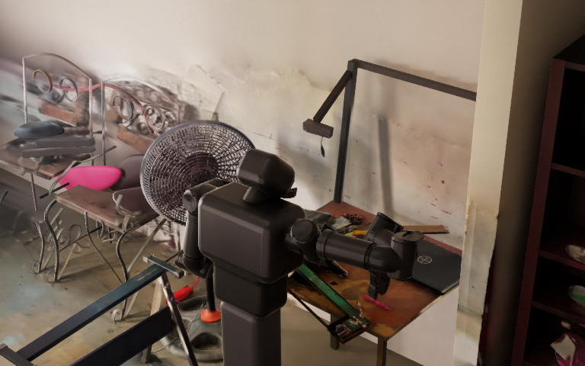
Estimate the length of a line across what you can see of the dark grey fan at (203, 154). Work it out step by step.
True span ≈ 47.6 cm
Edge pixels: (147, 201), (236, 128)
Apparent span = sqrt((236 - 147)^2 + (201 - 128)^2) = 115 px
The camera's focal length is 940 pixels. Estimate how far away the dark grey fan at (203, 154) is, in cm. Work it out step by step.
Distance = focal length * true span / apparent span = 940 * 47.6 / 115 = 389.1 cm
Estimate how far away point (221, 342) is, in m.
4.227
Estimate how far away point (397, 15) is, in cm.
352.8
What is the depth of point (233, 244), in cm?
296.2
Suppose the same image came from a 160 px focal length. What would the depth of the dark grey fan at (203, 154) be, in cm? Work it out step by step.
Distance = focal length * true span / apparent span = 160 * 47.6 / 115 = 66.2 cm
